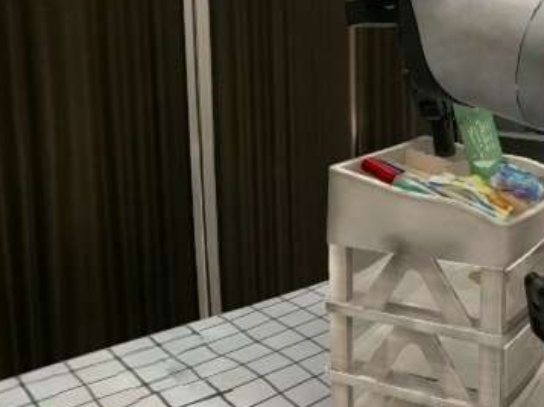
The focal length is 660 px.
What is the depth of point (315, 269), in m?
1.234
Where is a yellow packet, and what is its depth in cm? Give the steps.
Position in the image: (483, 195)
Opposite edges: (437, 173), (513, 205)
Size in pixels = √((513 - 437)² + (205 - 173)²) = 82 px
Physical size ≈ 6.8 cm
Depth = focal length · physical size / size in pixels = 660 · 6.8 / 82 = 54.7 cm
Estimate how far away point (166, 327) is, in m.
1.147
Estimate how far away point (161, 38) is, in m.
1.097
